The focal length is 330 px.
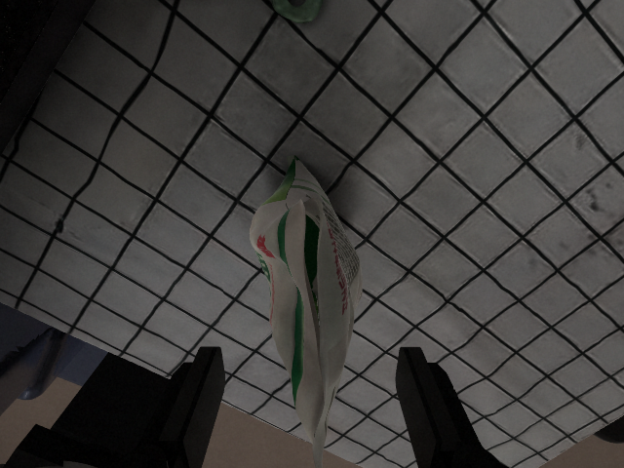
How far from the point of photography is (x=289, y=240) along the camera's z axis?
0.393 ft

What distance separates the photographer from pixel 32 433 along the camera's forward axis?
34.6cm

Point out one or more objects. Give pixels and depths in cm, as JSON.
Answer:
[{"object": "white food packet", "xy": [329, 268], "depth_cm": 11.9}]

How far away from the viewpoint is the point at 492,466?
8.0 centimetres

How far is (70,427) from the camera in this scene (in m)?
0.363

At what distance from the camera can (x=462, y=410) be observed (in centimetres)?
10.0

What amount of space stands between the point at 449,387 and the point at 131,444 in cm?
43.1

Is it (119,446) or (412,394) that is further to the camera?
(119,446)

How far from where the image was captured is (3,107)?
0.194m

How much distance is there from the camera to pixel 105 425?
0.385 meters

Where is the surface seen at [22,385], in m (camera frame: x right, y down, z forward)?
(-0.427, 0.224, 0.483)

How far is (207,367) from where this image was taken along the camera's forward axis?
0.110 m

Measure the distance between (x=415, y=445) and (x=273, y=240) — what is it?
86 millimetres

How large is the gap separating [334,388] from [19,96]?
0.808 feet

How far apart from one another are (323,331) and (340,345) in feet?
0.062

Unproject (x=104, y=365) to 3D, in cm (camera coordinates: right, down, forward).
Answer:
(-27.5, 17.4, 43.5)

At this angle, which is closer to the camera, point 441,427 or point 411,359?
point 441,427
